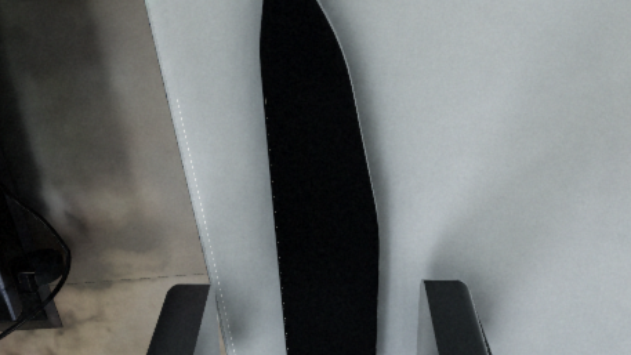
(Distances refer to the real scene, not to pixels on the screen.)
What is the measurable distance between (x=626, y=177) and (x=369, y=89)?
3.7 centimetres

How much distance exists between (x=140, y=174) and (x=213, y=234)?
1.01 metres

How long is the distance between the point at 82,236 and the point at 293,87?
1118mm

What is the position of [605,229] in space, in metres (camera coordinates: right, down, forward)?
(0.041, 0.007, 0.100)

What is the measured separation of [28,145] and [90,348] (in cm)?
38.6

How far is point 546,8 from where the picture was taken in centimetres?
8.7

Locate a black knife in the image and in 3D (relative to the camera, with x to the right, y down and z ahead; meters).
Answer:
(315,86), at (0.000, -0.011, 0.089)

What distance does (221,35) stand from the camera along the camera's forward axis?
9.1 cm

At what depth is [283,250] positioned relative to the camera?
10.0cm

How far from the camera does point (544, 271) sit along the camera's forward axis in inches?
4.08

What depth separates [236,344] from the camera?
0.11 meters

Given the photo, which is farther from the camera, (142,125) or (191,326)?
(142,125)

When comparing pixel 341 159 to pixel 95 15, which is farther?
pixel 95 15

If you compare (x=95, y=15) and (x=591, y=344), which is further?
(x=95, y=15)

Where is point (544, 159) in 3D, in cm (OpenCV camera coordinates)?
(3.1, -0.2, 9.6)

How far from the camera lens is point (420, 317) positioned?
10.2 centimetres

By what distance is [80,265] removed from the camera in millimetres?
1166

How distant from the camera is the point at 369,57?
91 mm
